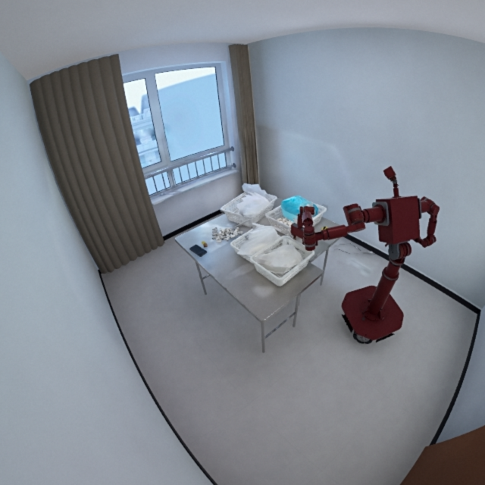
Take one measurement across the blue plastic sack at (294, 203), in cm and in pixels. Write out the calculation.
Physical size ≈ 24.0 cm
Edge pixels: (284, 216), (300, 196)
Size in the image = sqrt((300 - 284)^2 + (216 - 196)^2) = 26 px
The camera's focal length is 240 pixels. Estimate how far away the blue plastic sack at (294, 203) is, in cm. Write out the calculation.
Depth = focal length * physical size / size in the image = 240 * 24.0 / 26 = 221.5 cm
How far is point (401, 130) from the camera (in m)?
1.841
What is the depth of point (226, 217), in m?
2.260
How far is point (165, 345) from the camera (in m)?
2.043
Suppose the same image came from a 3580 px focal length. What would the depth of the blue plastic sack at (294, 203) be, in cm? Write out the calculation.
Depth = focal length * physical size / size in the image = 3580 * 24.0 / 26 = 3304.6 cm
